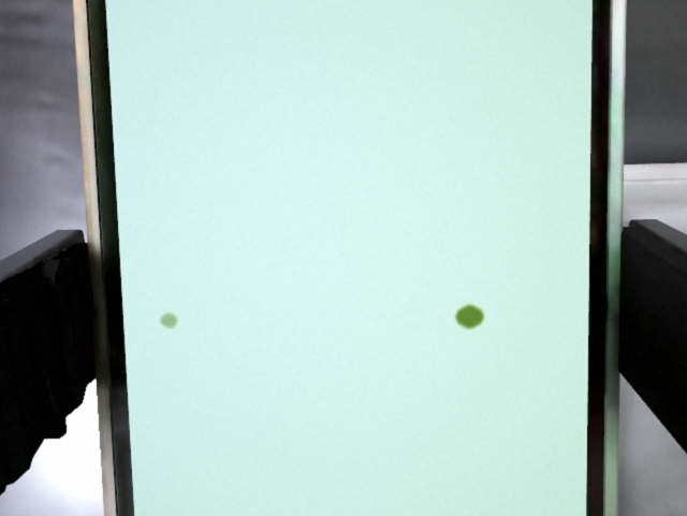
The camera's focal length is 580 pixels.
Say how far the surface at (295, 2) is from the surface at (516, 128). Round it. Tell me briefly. Around 0.03m, point to point.
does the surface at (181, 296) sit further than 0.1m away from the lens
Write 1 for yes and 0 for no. 0
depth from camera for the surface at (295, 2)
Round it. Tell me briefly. The depth is 0.08m.
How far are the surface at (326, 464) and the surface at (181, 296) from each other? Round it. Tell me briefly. It's about 0.03m.
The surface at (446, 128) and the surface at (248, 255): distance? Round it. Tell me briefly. approx 0.03m
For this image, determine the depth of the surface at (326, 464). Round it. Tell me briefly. Its depth is about 0.08m.
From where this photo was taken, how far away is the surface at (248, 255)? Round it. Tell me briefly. Somewhere near 0.08m.
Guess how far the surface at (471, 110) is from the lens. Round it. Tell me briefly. The camera is 0.08m from the surface at (471, 110).
